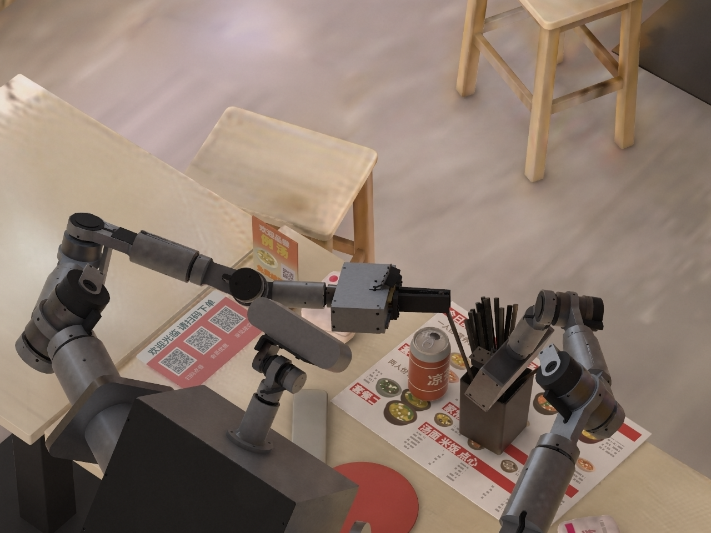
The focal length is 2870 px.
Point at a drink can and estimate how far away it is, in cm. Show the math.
Location: (432, 348)
Edge pixels: (427, 400), (431, 327)
Span in pixels = sqrt((431 - 427)^2 + (400 - 327)^2) = 73 px
Real span ≈ 12.3 cm
Depth = focal length * real span / span in pixels = 2870 * 12.3 / 73 = 483.6 cm
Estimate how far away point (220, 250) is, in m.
4.84
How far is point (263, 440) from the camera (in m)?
3.94
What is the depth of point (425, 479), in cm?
450.8
